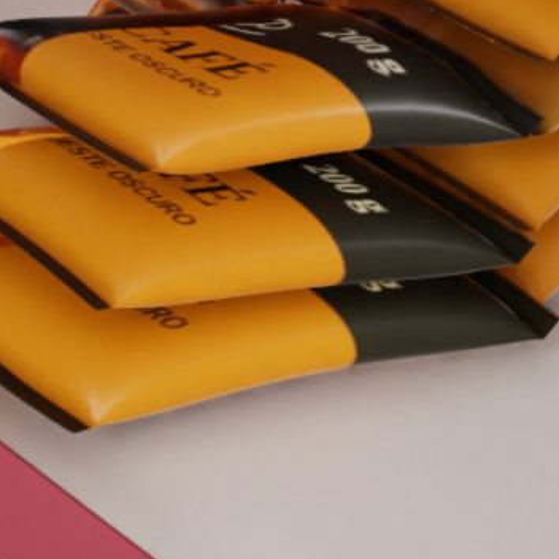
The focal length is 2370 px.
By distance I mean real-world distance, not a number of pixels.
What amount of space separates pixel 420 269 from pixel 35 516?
0.152 meters

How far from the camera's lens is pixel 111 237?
2.551 ft

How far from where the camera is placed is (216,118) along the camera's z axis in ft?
2.532

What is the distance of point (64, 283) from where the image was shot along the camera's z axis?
772 mm

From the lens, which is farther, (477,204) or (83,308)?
(477,204)

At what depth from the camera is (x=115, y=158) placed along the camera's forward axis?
76.7 cm

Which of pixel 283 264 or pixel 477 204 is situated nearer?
pixel 283 264

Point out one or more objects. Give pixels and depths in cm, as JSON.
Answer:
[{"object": "orange coffee bag", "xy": [89, 67], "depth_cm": 78.9}]

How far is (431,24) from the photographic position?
815mm

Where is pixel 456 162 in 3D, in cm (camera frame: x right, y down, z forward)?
(6.2, -4.1, 82.8)

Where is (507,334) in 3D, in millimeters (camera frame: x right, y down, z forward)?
(78, 19, 810)

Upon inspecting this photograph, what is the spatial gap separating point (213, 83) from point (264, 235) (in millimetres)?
53

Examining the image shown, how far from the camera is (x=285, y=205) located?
788 mm

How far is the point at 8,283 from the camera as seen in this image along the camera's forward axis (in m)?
0.806

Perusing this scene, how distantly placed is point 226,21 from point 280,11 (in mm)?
19

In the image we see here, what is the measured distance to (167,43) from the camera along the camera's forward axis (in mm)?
796

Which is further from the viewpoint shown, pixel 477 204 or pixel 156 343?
pixel 477 204

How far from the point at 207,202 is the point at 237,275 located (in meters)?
0.027
